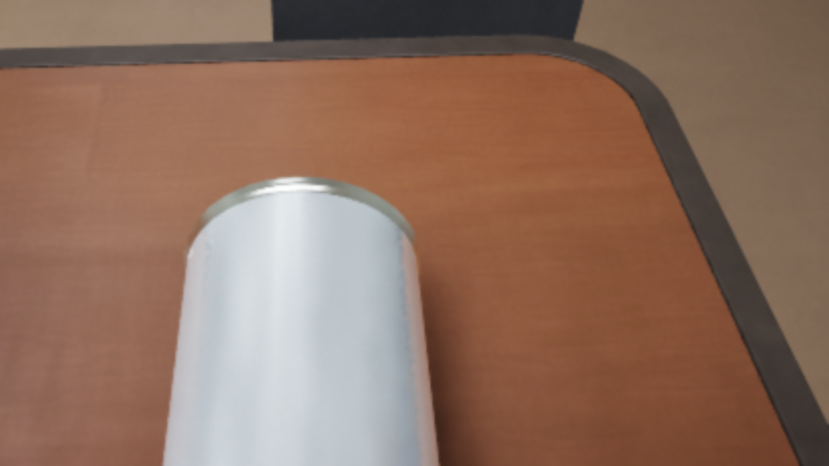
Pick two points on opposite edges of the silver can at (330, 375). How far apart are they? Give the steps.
True size ≈ 4.8 cm
Edges: (173, 375), (428, 375)
Size in pixels = 428 − 173 = 255 px
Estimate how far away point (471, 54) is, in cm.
30.1
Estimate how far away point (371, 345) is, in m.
0.158
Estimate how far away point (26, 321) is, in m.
0.225
